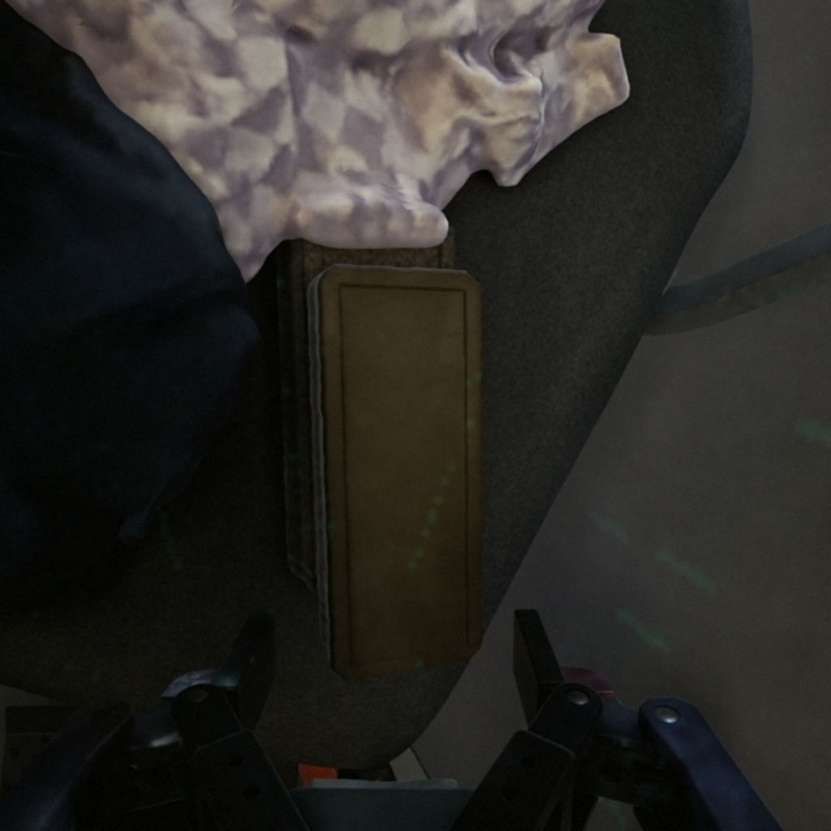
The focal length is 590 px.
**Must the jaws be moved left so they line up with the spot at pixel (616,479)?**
nope

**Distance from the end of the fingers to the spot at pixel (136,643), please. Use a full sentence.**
The spot at pixel (136,643) lies roughly 10.6 cm from the fingertips.

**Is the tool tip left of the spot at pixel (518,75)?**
yep

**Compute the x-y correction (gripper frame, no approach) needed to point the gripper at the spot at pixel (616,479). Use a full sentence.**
To center the spot at pixel (616,479) on the tool axis, the gripper moves 20.0 cm right and 6.5 cm down.

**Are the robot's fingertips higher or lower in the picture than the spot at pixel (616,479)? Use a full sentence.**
In the picture, the robot's fingertips appear lower than the spot at pixel (616,479).

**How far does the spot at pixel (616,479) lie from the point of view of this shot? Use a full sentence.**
The distance between the camera and the spot at pixel (616,479) comes out to 57.0 cm.

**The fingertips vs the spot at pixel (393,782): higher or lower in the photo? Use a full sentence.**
The fingertips are higher in the photo.

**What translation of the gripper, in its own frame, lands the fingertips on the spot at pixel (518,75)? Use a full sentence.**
The TCP reaches the spot at pixel (518,75) after a tool-frame translation of 4.3 cm right, 18.3 cm up and 5.5 cm forward.

